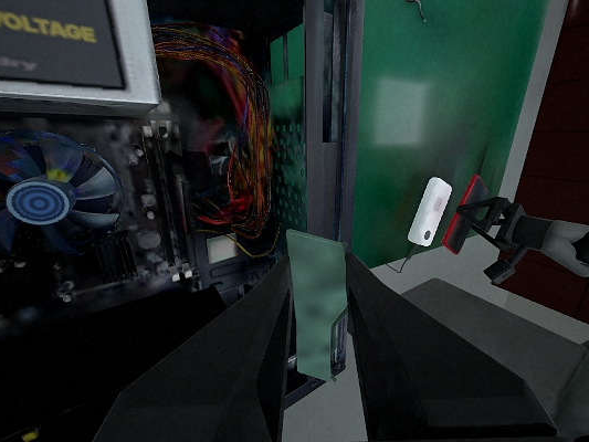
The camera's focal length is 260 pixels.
[request] What depth does the camera see the blue cpu fan cooler seen at column 58, row 201 at?
[reply] 192 mm.
[request] Seen from the camera, which is farther off, the grey-green flat strip seen at column 316, row 290 or the red phone seen at column 456, row 240?
[reply] The red phone.
[request] Estimate the distance that separates the grey-green flat strip seen at column 316, row 290 and the white power bank seen at column 435, row 186.
[reply] 521 mm.
[request] distance the blue cpu fan cooler seen at column 58, row 201 and the red phone seen at column 456, row 240
[reply] 618 mm.
[request] Does the camera see the white power bank seen at column 435, row 186 at a greater distance than the spot at pixel column 405, row 313?
[reply] Yes.
[request] Compare the spot at pixel column 129, row 376 with the spot at pixel column 442, row 200: which one is closer to the camera?
[reply] The spot at pixel column 129, row 376.
[request] Give me the depth of the spot at pixel column 1, row 117.
[reply] 211 mm.
[request] Could you estimate how far the spot at pixel column 182, row 295 is from the camera?
[reply] 302 mm.
